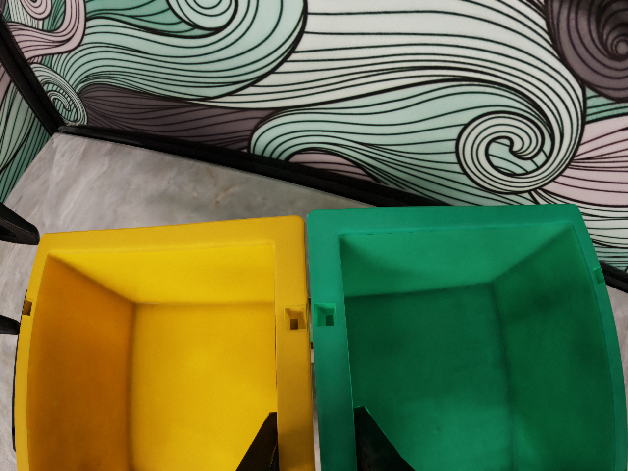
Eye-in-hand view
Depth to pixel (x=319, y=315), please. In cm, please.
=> about 9 cm
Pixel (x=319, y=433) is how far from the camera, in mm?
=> about 69 mm
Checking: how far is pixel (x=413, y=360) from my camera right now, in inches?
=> about 6 in
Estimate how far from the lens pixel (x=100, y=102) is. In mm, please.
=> about 353 mm
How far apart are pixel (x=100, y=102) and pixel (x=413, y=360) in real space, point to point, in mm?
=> about 507 mm
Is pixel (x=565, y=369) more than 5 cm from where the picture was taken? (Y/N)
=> Y
